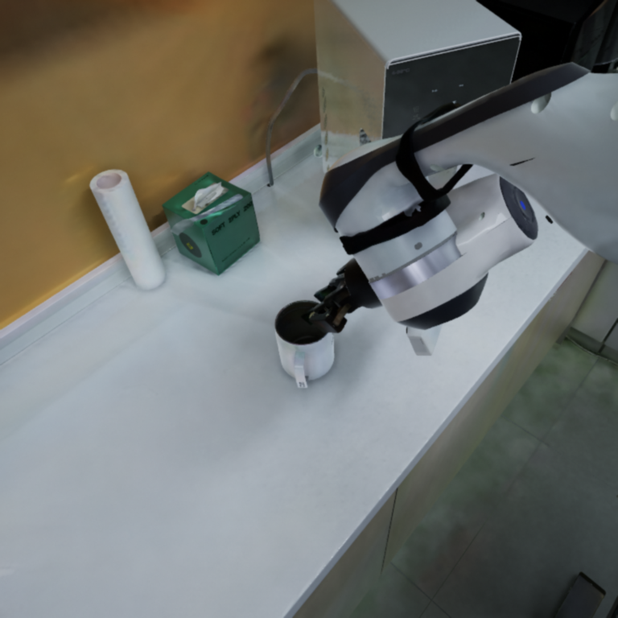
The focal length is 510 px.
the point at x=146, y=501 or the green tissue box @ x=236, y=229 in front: The point at x=146, y=501.
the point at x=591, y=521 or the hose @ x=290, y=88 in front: The hose @ x=290, y=88.
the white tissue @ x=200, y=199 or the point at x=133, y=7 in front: The point at x=133, y=7.
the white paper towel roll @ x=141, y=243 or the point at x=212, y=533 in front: The point at x=212, y=533.
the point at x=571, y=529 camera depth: 140.6 centimetres.
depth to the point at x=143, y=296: 90.7 centimetres.
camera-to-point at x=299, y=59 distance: 102.0 centimetres.
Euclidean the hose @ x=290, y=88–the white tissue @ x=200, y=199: 28.3 centimetres.
